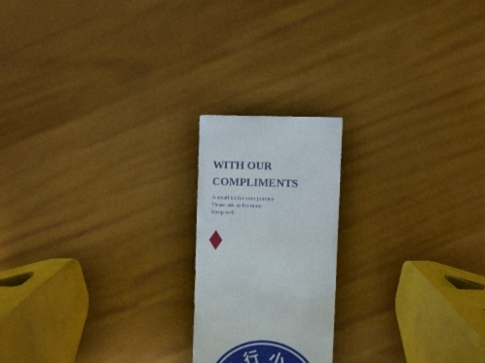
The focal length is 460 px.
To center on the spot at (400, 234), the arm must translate right.
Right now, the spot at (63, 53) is 0.07m from the gripper tips.
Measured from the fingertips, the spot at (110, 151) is 0.04m away.
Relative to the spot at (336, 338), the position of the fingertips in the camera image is higher.
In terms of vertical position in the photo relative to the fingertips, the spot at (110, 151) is further up.
